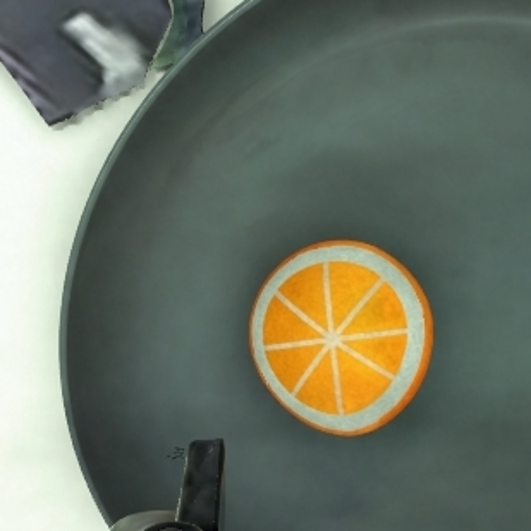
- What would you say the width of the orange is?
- 2.2 in
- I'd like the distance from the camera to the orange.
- 8.7 in
